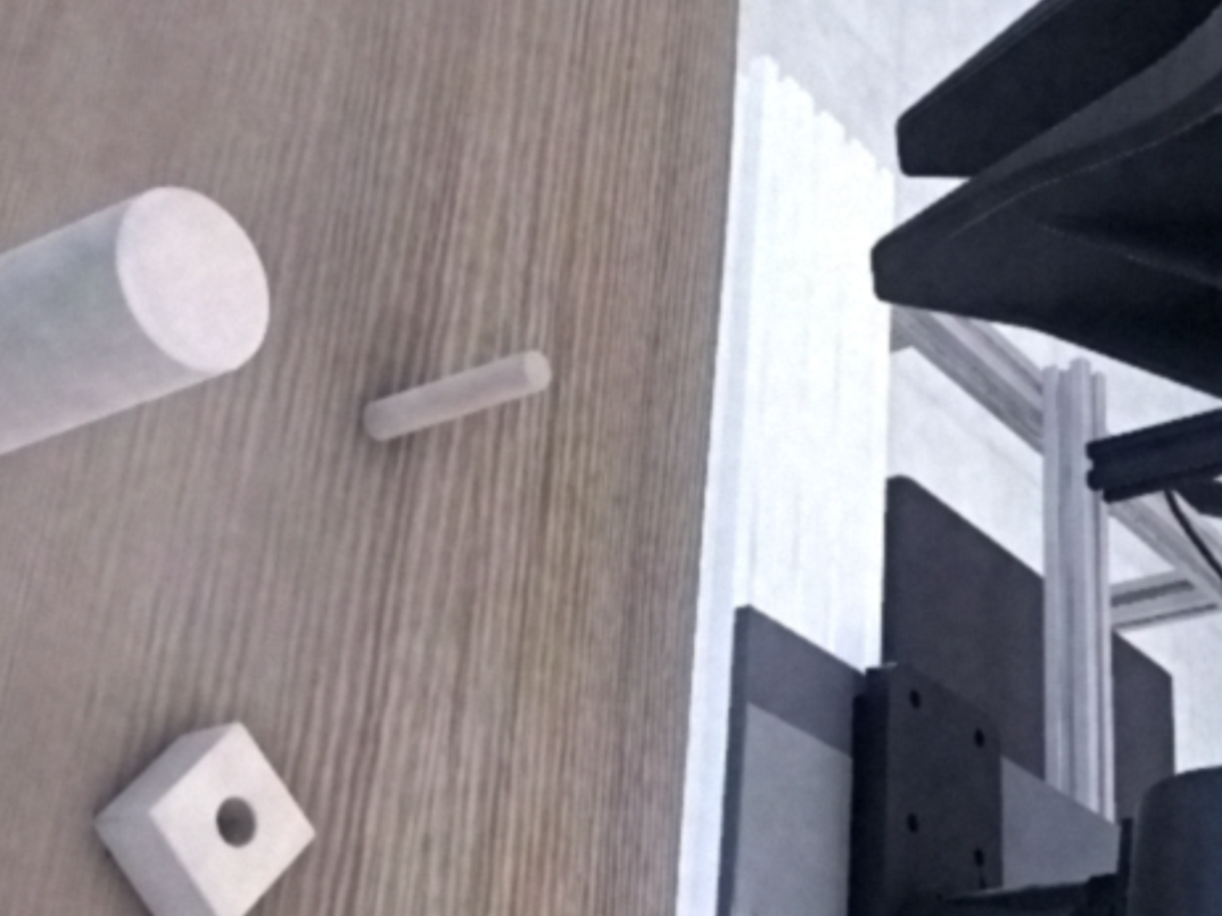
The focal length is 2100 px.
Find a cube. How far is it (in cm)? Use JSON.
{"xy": [201, 822], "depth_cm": 39.4}
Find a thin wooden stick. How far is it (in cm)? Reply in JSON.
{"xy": [457, 392], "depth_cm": 46.3}
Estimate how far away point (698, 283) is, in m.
0.61
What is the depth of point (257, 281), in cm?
33.1
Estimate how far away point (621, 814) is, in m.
0.53
